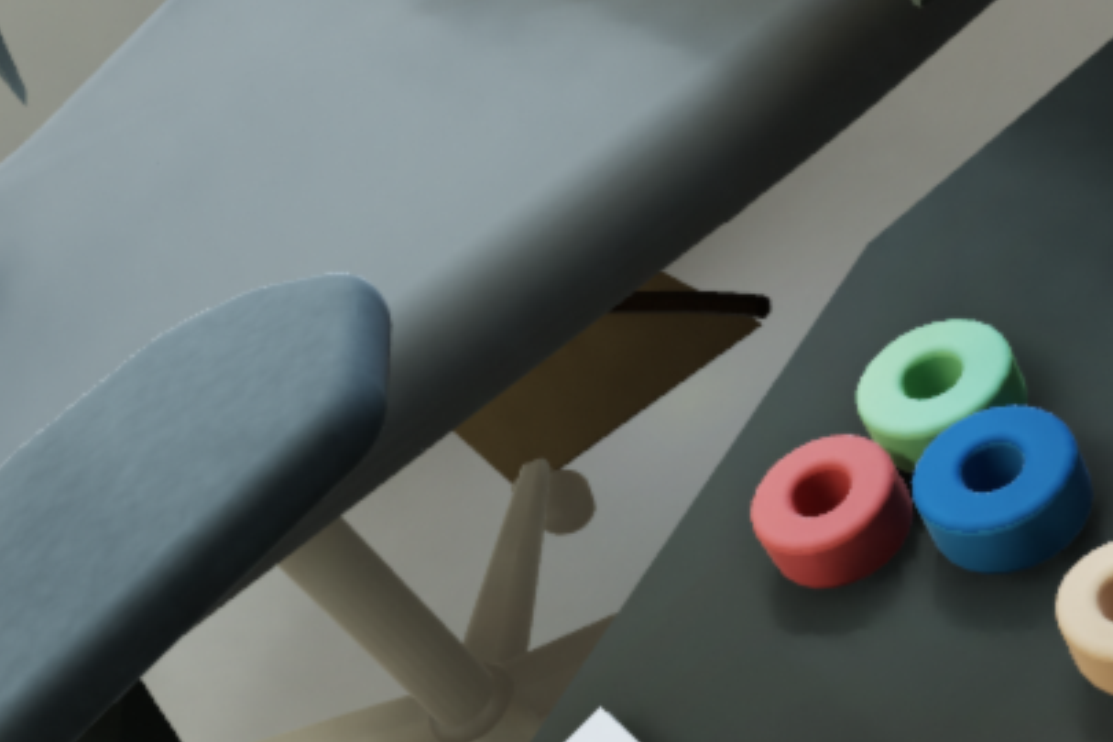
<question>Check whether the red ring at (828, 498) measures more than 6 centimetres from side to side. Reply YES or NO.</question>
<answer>NO.</answer>
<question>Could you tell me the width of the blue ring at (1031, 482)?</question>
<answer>About 3.4 centimetres.</answer>
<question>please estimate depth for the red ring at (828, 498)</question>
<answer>About 32.2 centimetres.</answer>
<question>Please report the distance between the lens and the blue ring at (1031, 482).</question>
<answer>About 28.1 centimetres.</answer>
